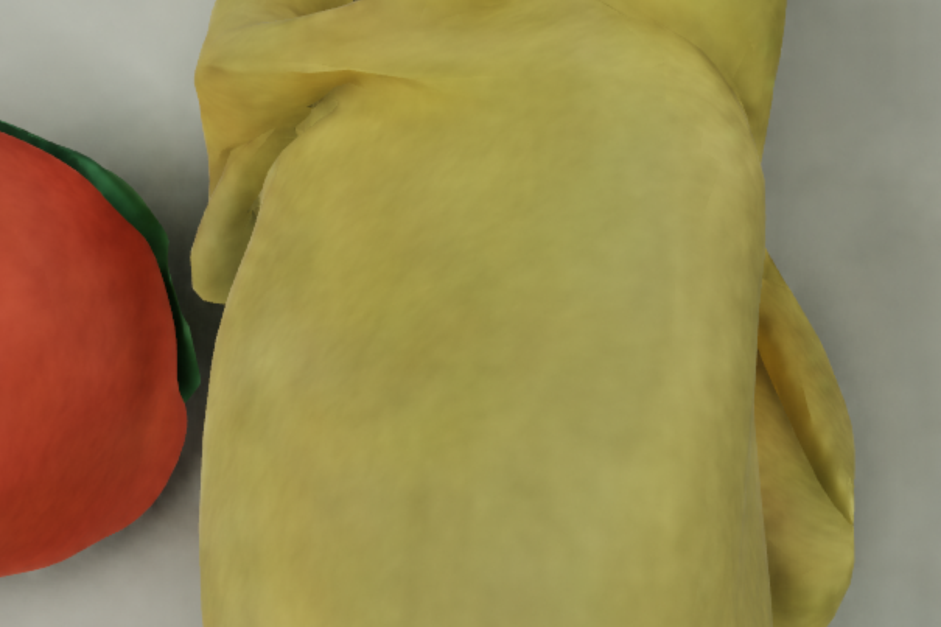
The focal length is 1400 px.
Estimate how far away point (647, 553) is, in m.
0.100
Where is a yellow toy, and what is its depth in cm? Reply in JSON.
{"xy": [500, 89], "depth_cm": 11.5}
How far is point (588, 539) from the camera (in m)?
0.100
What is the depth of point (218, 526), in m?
0.112
